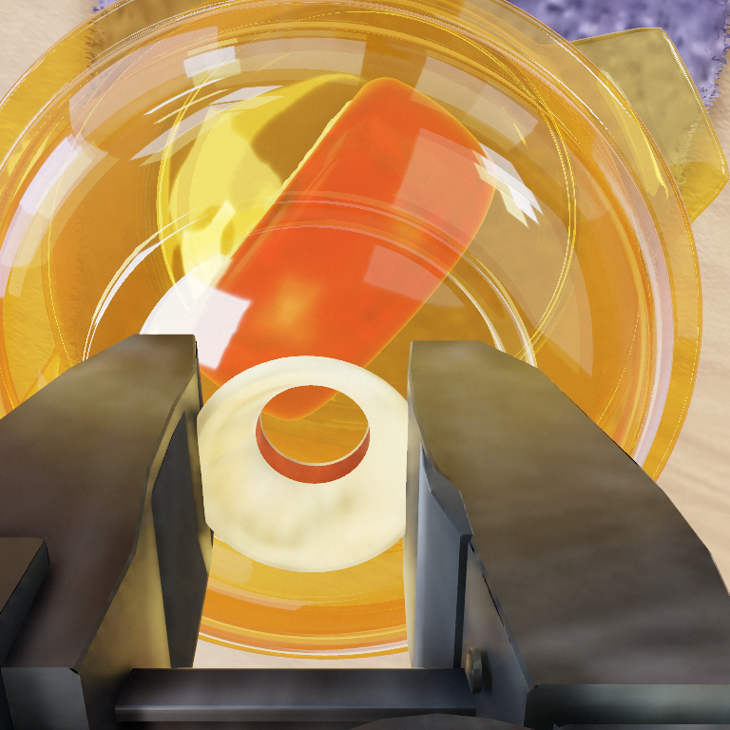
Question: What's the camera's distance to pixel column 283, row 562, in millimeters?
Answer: Roughly 85 mm from the viewpoint.

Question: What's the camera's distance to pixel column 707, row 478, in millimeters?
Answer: Roughly 192 mm from the viewpoint.

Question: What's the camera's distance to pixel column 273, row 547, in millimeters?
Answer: Roughly 85 mm from the viewpoint.

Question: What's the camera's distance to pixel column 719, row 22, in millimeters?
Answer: Roughly 140 mm from the viewpoint.

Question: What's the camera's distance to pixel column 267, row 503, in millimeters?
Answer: Roughly 87 mm from the viewpoint.

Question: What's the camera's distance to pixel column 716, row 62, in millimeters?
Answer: Roughly 142 mm from the viewpoint.

